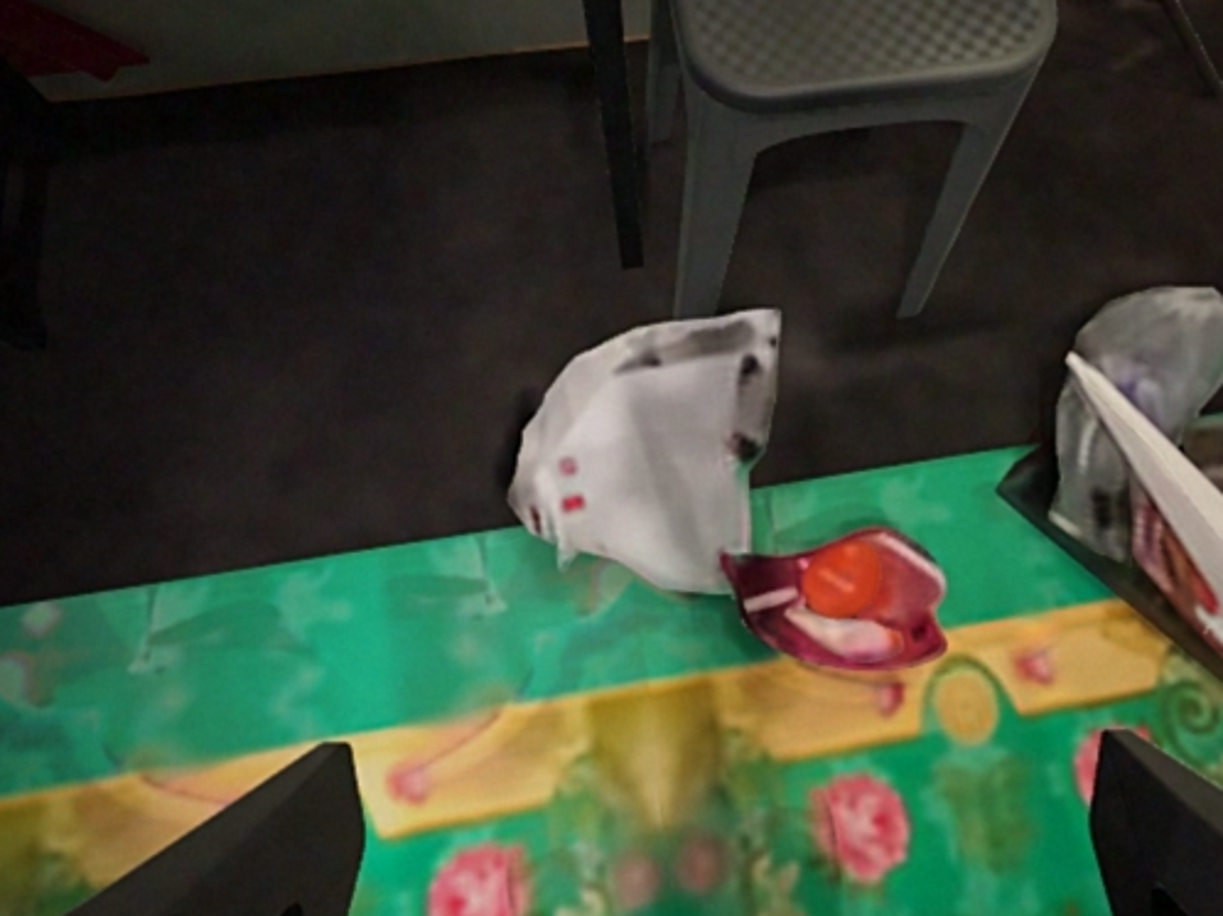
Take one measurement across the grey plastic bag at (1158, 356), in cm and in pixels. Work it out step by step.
True span ≈ 13.0 cm
Edges: (1123, 395), (1218, 292)
Apparent span = √((1218 − 1123)² + (395 − 292)²) = 140 px
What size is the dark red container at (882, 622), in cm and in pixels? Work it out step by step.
True span ≈ 18.7 cm
Edges: (744, 624), (945, 587)
Apparent span = √((945 − 744)² + (624 − 587)²) = 204 px
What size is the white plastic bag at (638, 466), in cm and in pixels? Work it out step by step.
True span ≈ 22.1 cm
Edges: (623, 561), (662, 324)
Apparent span = √((662 − 623)² + (561 − 324)²) = 240 px
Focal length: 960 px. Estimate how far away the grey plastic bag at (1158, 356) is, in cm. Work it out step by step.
Depth = focal length × true span / apparent span = 960 × 13.0 / 140 = 89.1 cm
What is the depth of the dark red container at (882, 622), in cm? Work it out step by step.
Depth = focal length × true span / apparent span = 960 × 18.7 / 204 = 88.0 cm
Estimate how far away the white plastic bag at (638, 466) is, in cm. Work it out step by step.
Depth = focal length × true span / apparent span = 960 × 22.1 / 240 = 88.4 cm
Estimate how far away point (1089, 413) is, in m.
0.904
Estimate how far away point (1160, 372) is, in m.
0.883
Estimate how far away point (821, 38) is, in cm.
66.2
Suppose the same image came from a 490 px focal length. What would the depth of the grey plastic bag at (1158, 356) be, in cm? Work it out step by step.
Depth = focal length × true span / apparent span = 490 × 13.0 / 140 = 45.5 cm
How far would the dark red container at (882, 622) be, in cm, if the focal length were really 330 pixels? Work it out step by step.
Depth = focal length × true span / apparent span = 330 × 18.7 / 204 = 30.2 cm
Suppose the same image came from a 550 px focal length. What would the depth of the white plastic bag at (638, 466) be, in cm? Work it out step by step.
Depth = focal length × true span / apparent span = 550 × 22.1 / 240 = 50.6 cm
